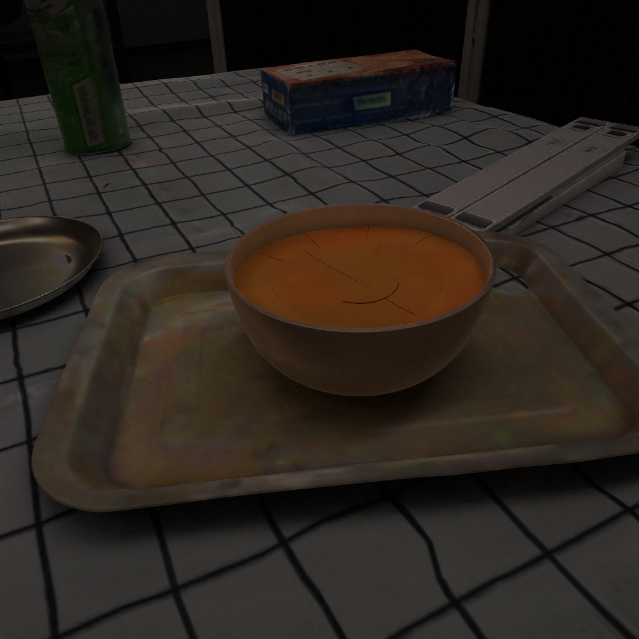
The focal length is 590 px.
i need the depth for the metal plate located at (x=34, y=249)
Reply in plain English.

The depth is 40.1 cm.

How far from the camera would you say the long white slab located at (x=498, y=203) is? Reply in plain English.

About 40.3 cm.

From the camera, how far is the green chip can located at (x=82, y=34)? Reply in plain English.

Its depth is about 52.2 cm.

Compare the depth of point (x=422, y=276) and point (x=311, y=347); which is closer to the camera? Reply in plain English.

Point (x=311, y=347) is the nearer one.

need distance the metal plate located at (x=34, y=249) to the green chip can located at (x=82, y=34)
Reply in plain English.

Straight line: 24.0 cm.

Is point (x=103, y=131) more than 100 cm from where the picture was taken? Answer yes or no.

No

